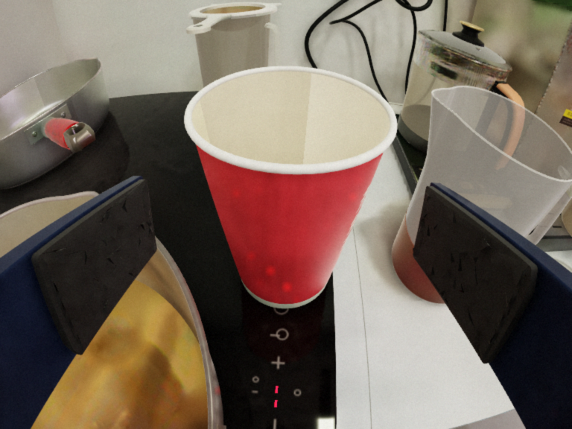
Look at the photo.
- Between the empty steel saucepan seen at (x=67, y=115) and the black cord seen at (x=369, y=55), which is at greater depth?
- The black cord, by depth.
- Find the depth of the white strainer seen at (x=227, y=9). Round it.
- About 43 centimeters from the camera.
- Compare the depth of the point at (x=73, y=8) and the red paper cup seen at (x=272, y=140). Which is farther?
- The point at (x=73, y=8) is farther.
- what depth is the point at (x=173, y=357) at
Round it.
- 16 centimeters or so.
